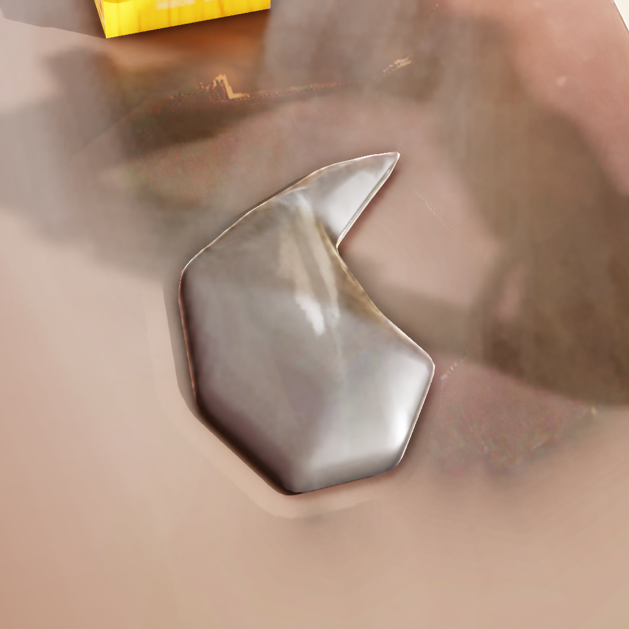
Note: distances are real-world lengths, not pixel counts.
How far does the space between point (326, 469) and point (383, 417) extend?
0.04m

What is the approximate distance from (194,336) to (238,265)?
0.171ft

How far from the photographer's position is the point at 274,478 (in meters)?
0.83

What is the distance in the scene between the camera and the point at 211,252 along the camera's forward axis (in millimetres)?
896

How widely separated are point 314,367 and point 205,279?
8.8cm

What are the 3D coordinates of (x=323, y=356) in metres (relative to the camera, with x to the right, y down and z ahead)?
(0.005, 0.024, 0.857)

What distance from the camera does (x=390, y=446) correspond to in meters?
0.84

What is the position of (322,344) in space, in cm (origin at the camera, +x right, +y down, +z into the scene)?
(0.4, 1.7, 86.1)

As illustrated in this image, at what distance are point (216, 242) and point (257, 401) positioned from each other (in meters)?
0.11

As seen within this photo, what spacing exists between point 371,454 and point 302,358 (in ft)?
0.22

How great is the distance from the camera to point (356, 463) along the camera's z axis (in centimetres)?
83.7

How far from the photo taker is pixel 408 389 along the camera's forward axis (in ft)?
2.81

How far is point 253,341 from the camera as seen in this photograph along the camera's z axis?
86.2 cm

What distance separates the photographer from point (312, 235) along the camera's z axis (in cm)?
90.2

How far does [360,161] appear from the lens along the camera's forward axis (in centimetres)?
94.2

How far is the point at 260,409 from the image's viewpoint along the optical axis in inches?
33.27

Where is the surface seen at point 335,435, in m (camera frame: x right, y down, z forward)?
(0.012, 0.068, 0.838)

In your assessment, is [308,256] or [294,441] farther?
[308,256]

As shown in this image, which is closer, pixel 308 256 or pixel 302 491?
pixel 302 491

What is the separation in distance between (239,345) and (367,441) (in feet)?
0.30
